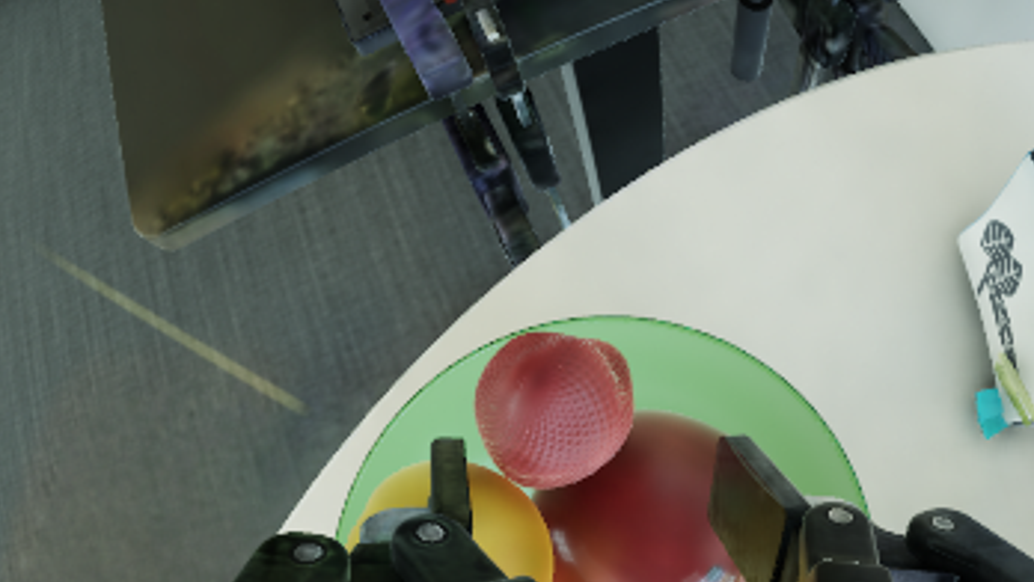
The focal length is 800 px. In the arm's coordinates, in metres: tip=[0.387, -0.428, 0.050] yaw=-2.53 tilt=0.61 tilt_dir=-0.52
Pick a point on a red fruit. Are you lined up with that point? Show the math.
Red fruit: pixel (542, 423)
Spot straight below the gripper: (604, 490)
Error right in the picture ≈ -0.012 m
Error up in the picture ≈ 0.016 m
Picture right, in the arm's axes = (cos(yaw), sin(yaw)) = (cos(-2.53), sin(-2.53)) = (-0.819, -0.574)
Picture up, in the arm's axes = (-sin(yaw), cos(yaw)) = (0.574, -0.819)
Move = error right · picture right + error up · picture up = -0.012 · (-0.819, -0.574) + 0.016 · (0.574, -0.819) = (0.019, -0.006) m
New position = tip + move = (0.387, -0.428) + (0.019, -0.006) = (0.406, -0.434) m
Distance to move = √(0.019² + (-0.006)²) = 0.01992 m
Lined up (within 0.02 m)? 0.01992 < 0.02, so yes
